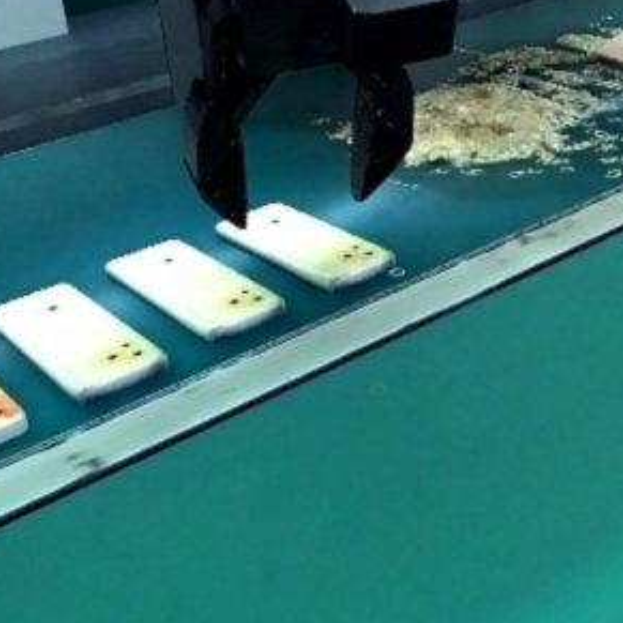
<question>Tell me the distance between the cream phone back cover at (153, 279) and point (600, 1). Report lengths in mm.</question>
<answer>704mm</answer>
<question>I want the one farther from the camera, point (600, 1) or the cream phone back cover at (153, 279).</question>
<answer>point (600, 1)</answer>
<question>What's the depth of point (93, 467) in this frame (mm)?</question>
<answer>504mm</answer>
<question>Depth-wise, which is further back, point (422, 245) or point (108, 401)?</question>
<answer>point (422, 245)</answer>
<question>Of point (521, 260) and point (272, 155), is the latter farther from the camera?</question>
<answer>yes</answer>
